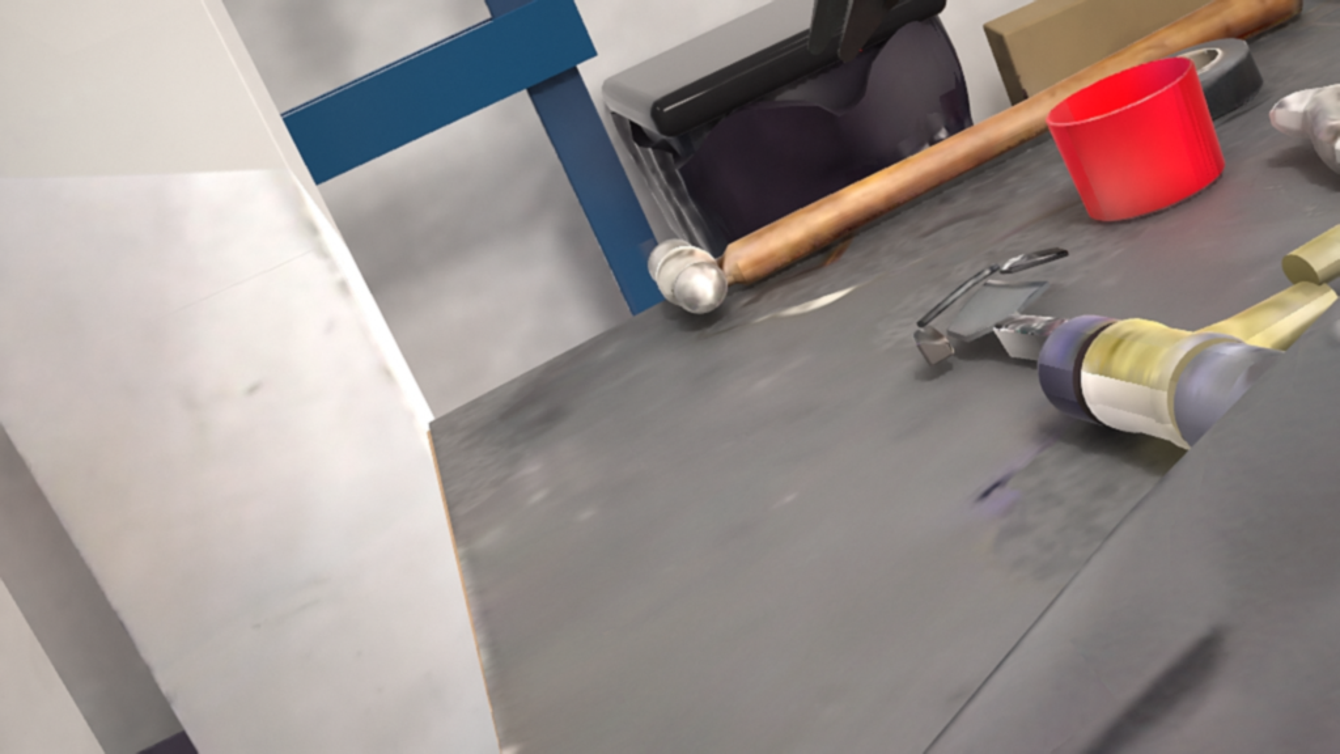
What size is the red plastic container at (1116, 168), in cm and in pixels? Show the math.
Real span ≈ 5.5 cm
Edge pixels: (1069, 171), (1208, 111)
Apparent span = √((1208 − 1069)² + (171 − 111)²) = 151 px
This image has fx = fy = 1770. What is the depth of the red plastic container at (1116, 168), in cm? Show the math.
Depth = focal length × real span ÷ apparent span = 1770 × 5.5 ÷ 151 = 64.5 cm
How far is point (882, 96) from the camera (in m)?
2.451
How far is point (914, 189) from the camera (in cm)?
81.5
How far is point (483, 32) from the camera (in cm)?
238.7
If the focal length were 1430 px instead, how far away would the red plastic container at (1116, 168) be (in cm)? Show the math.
Depth = focal length × real span ÷ apparent span = 1430 × 5.5 ÷ 151 = 52.1 cm
